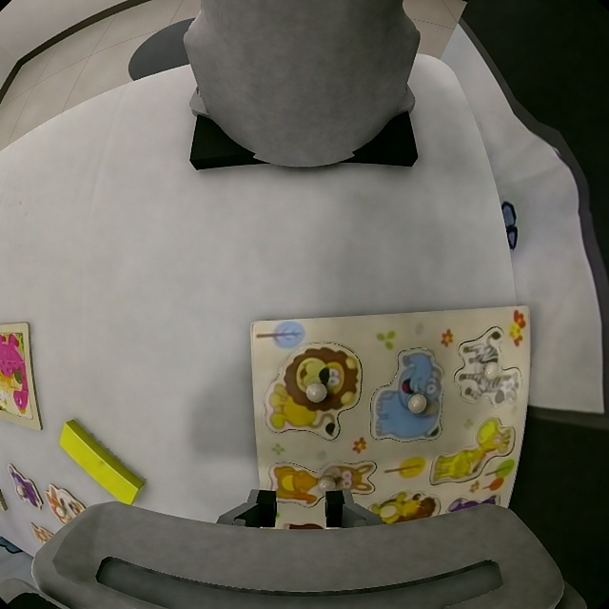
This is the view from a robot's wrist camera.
Prompt: please estimate depth for the yellow block at <109, 478>
Response: Approximately 0.175 metres

Prompt: Depth estimate for the wooden animal peg puzzle board at <449, 467>, please.
Response: Approximately 0.187 metres

Prompt: Which is the far one, point <122, 187> or point <370, 127>?
Response: Point <122, 187>

Prompt: Which sits in front relative to the camera, point <164, 227> or point <344, 140>?
Response: Point <344, 140>

